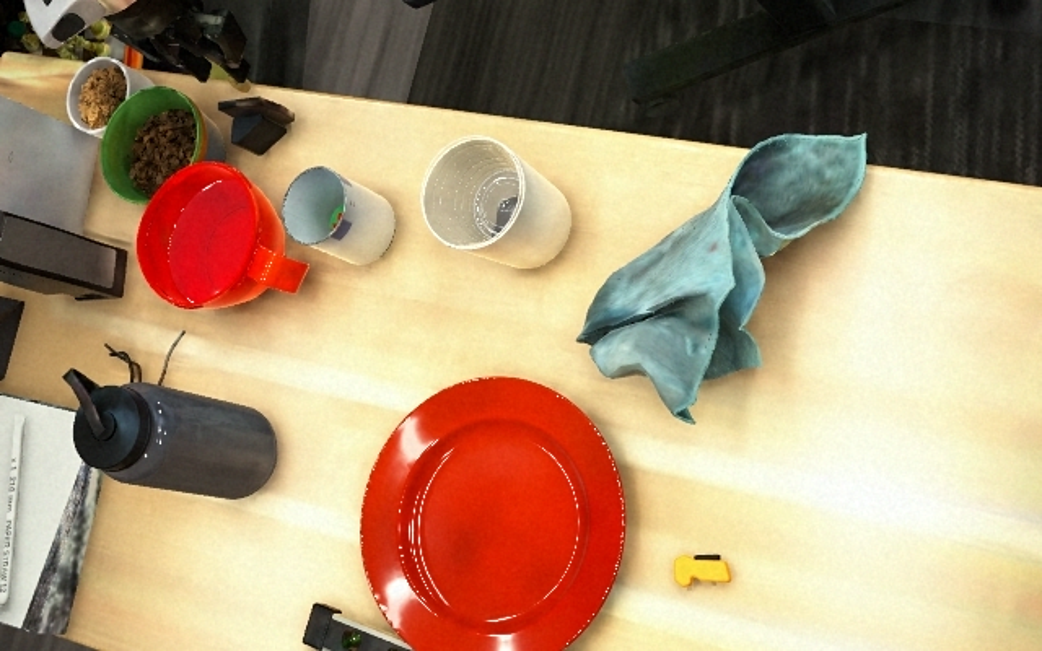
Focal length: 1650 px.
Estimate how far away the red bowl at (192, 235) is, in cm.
161.6
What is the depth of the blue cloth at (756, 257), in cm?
137.1
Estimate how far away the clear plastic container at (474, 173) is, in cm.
141.2
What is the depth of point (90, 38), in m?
2.48
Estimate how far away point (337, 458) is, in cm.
154.5
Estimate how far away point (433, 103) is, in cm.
276.6
